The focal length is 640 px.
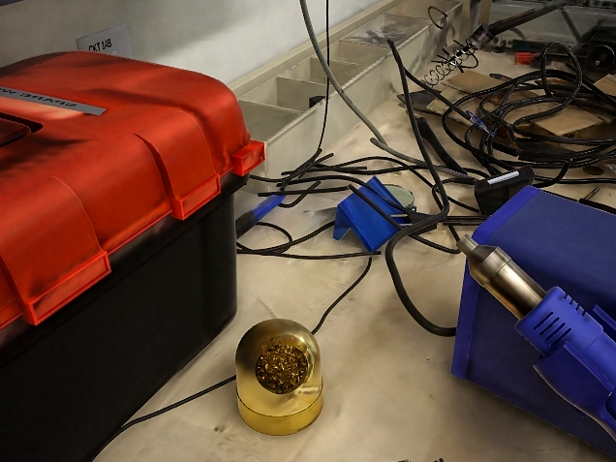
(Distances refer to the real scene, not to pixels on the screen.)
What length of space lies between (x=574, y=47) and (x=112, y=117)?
3.183 feet

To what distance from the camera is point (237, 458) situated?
17.97 inches

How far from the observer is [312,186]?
30.82 inches

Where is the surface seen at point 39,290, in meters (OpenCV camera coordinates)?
(-0.141, 0.031, 0.336)

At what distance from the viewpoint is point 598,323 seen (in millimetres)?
378

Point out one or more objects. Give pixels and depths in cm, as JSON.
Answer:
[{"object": "brass tip cleaner", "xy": [282, 355], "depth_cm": 44.6}]

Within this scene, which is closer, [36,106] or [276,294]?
[36,106]

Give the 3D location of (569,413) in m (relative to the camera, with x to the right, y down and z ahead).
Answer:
(0.186, 0.129, 0.453)

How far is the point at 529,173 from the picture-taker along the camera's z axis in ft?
2.301

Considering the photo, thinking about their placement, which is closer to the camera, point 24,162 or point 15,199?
point 15,199

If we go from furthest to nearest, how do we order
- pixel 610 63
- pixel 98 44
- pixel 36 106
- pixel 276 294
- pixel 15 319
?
pixel 610 63 > pixel 98 44 > pixel 276 294 > pixel 36 106 > pixel 15 319

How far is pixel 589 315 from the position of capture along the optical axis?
1.243 feet

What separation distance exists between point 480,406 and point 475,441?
0.114 ft

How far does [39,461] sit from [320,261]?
331mm

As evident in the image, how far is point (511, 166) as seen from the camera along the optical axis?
0.809m

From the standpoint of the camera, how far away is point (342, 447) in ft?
1.518

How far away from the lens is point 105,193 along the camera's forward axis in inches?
14.80

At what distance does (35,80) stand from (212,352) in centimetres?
25.9
